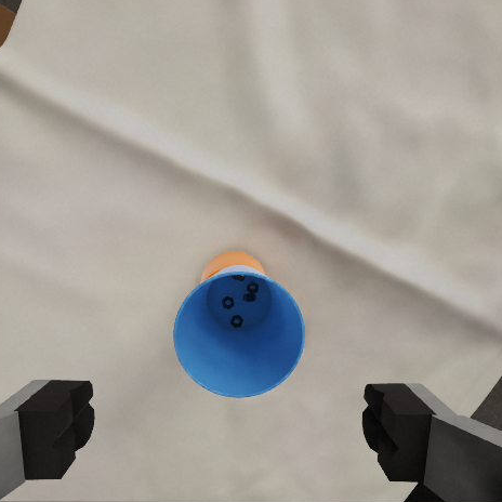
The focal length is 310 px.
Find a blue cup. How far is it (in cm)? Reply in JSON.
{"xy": [249, 348], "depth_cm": 19.6}
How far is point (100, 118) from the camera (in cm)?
27.6
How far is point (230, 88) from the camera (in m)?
0.276
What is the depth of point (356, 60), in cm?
27.3
